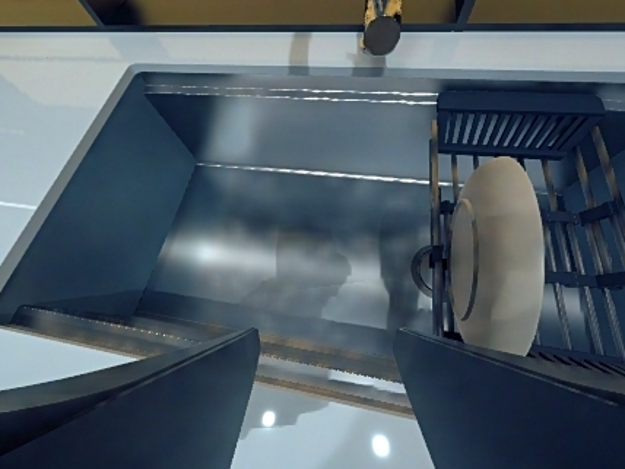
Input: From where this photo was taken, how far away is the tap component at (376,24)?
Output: 28.1 centimetres.
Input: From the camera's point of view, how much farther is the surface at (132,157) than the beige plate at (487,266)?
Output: 26.8 centimetres.
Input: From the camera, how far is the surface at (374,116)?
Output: 41.5 centimetres.
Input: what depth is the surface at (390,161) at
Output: 50.8 centimetres.
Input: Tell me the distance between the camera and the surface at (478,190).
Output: 20.8 centimetres.
